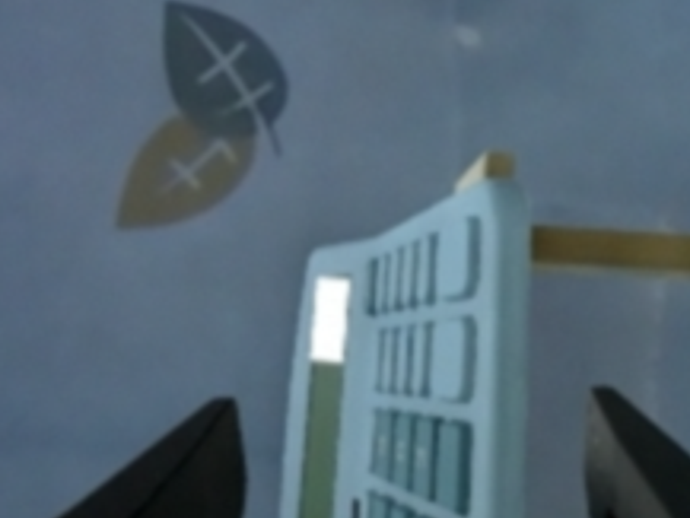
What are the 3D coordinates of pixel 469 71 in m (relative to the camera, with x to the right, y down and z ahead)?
(0.051, -0.076, 0.350)

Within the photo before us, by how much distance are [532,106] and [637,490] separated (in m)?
0.287

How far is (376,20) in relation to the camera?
344mm

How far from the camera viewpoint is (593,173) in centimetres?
35.3

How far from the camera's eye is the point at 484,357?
18.0 cm

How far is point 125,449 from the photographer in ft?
1.142

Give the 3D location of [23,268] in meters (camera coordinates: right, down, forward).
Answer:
(-0.113, 0.001, 0.343)

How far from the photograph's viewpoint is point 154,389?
13.74 inches

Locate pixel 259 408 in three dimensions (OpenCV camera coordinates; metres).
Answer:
(-0.029, 0.054, 0.347)

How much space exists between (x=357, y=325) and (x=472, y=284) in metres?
0.103

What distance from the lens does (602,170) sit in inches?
13.92

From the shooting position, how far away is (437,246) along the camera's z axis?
216 mm

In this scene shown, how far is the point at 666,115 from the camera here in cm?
35.5

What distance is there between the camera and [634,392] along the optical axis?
1.117ft
